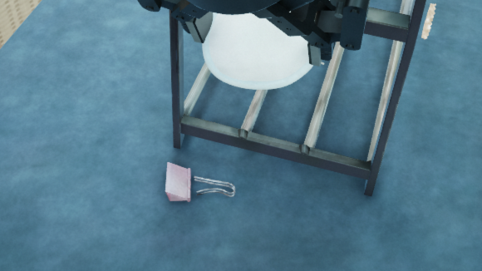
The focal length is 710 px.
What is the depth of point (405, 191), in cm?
62.5
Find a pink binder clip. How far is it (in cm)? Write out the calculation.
Position in the image: (176, 173)
Edges: (177, 165), (177, 201)
Size in the image = 201 - 165 = 36 px
Actual size ≈ 3.2 cm
Distance from the camera = focal length × actual size / size in the image = 710 × 3.2 / 36 = 63.1 cm
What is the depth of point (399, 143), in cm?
66.5
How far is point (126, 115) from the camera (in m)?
0.68
